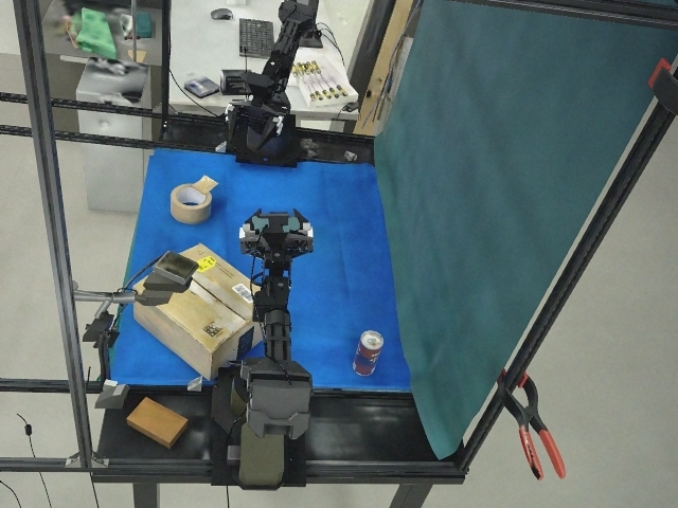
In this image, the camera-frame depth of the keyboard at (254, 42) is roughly 8.7 ft.
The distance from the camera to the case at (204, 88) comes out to 7.7 ft.
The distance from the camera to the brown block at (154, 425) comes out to 4.6 ft.
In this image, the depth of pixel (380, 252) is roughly 6.3 ft.
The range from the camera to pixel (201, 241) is 6.0 ft.
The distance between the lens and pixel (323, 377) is 5.2 ft.
